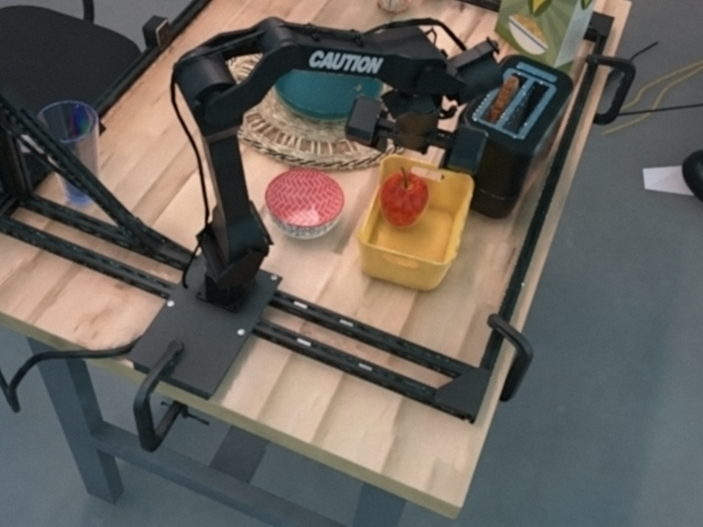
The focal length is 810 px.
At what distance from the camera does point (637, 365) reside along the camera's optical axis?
212.7cm

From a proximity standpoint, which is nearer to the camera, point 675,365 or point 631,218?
point 675,365

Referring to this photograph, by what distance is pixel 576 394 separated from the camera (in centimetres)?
205.3

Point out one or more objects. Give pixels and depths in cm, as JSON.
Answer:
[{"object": "red apple", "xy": [400, 200], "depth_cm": 120.3}]

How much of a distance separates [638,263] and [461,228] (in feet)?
4.431

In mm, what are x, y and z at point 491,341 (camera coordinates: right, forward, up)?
(194, 1132, -108)

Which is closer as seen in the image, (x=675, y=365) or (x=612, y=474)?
(x=612, y=474)

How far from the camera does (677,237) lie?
242.4 centimetres

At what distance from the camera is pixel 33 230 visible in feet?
3.856

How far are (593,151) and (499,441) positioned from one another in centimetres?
111.7

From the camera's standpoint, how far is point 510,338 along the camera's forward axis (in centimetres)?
112.9

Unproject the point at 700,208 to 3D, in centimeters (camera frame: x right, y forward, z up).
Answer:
(107.0, 251.0, 16.9)

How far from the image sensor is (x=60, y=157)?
109.1 cm

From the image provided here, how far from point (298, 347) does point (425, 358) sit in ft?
0.568

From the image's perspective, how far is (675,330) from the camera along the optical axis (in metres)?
2.209

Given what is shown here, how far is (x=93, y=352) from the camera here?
3.505 ft

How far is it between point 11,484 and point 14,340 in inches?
14.90

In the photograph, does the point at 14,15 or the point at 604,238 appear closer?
the point at 14,15
